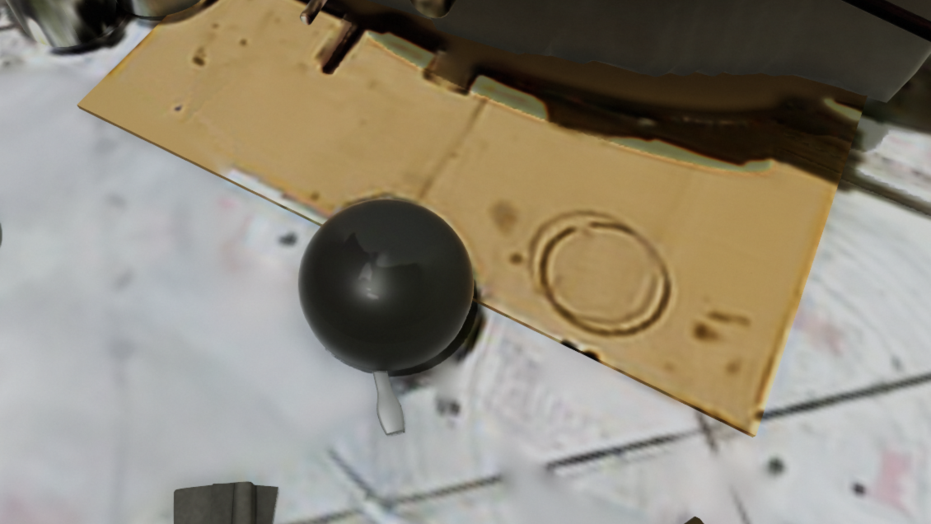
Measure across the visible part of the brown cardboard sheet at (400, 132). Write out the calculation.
Real size ~ 36.9 cm
Edges: (136, 46), (811, 267)
Apparent size = sqrt((811 - 136)**2 + (267 - 46)**2) = 710 px
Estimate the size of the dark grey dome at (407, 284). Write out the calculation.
Real size ~ 7.6 cm
Edges: (297, 284), (473, 284)
Apparent size = 473 - 297 = 176 px
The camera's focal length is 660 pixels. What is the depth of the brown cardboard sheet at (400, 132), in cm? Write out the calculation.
Distance = focal length * real size / apparent size = 660 * 36.9 / 710 = 34.3 cm
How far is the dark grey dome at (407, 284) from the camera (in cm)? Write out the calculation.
Distance = focal length * real size / apparent size = 660 * 7.6 / 176 = 28.5 cm
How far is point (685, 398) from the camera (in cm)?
28.7
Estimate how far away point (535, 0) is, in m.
0.312
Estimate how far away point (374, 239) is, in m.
0.276
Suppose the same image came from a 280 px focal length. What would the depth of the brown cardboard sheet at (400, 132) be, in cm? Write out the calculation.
Distance = focal length * real size / apparent size = 280 * 36.9 / 710 = 14.6 cm
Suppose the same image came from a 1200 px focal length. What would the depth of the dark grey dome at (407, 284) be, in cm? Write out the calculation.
Distance = focal length * real size / apparent size = 1200 * 7.6 / 176 = 51.8 cm
